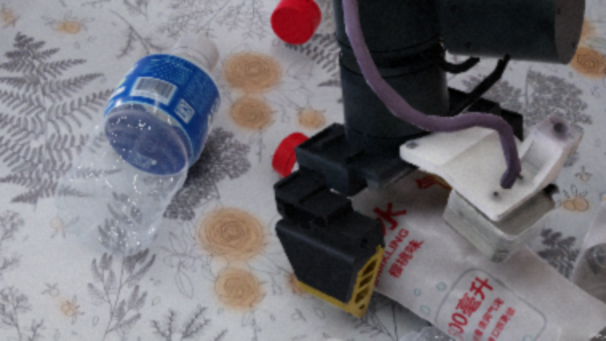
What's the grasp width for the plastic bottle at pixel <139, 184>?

approx. 6 centimetres

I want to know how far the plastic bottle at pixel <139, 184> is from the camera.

approx. 76 centimetres

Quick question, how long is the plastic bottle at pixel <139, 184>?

approx. 14 centimetres

